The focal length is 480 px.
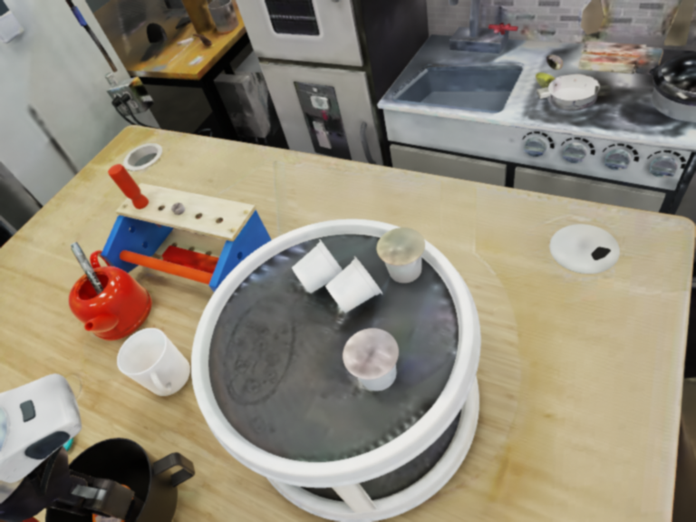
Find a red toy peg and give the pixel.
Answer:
[142,202]

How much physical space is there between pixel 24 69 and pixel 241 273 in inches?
49.50

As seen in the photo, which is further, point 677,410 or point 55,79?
point 55,79

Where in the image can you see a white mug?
(145, 355)

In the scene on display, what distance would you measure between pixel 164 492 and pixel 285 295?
27.5cm

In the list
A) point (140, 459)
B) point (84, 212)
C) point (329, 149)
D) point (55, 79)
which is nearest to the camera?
point (140, 459)

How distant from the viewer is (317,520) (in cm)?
56.1

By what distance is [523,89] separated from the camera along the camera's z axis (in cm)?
93.8

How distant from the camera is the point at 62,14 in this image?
143.5 centimetres

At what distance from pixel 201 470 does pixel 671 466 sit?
555mm

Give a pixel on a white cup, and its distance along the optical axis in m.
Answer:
(373, 366), 0.426 m

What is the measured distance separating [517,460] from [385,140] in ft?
2.492

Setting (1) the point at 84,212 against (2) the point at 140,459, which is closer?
(2) the point at 140,459

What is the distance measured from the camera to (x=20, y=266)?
0.957m

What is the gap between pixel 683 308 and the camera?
62.5 centimetres

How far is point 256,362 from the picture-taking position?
1.650ft

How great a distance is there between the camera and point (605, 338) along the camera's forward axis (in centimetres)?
62.2

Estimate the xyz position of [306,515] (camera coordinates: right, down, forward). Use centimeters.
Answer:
(-4.9, 30.1, 56.7)

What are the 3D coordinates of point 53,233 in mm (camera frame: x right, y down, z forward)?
(-618, -58, 1003)

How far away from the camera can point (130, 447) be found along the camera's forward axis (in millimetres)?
599

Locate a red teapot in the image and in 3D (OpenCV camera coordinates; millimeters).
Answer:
(118, 313), at (-362, 82, 754)
